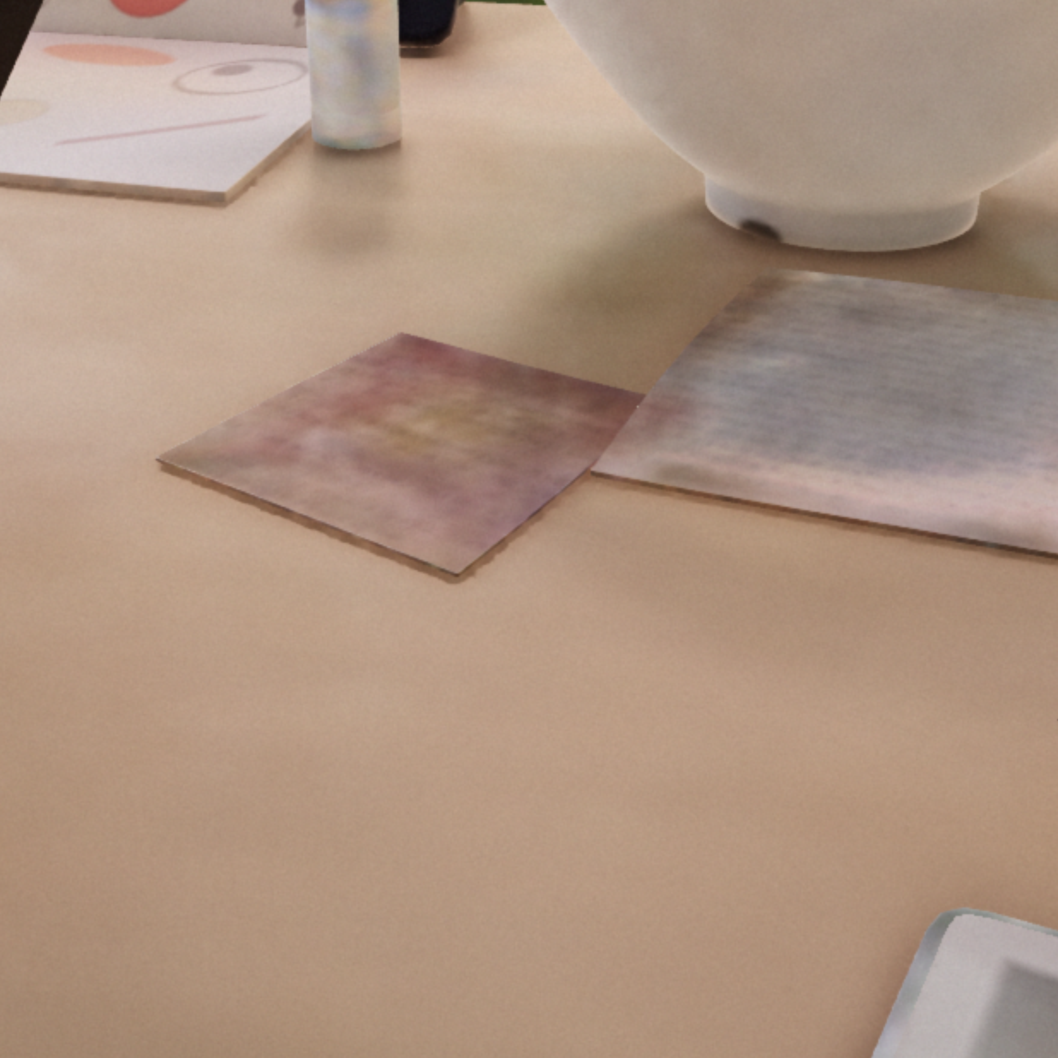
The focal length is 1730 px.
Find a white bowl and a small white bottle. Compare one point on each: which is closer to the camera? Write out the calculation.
White bowl: pixel (908, 48), depth ~ 35.9 cm
Small white bottle: pixel (365, 91), depth ~ 49.9 cm
Comparison: 35.9 < 49.9
Answer: white bowl
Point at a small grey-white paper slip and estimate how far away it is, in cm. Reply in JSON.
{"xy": [786, 392], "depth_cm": 35.3}
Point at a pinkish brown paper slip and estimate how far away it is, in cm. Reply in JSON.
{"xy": [372, 449], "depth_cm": 33.0}
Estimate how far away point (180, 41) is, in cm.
61.1
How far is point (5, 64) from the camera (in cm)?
25.4
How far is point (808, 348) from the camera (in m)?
0.373
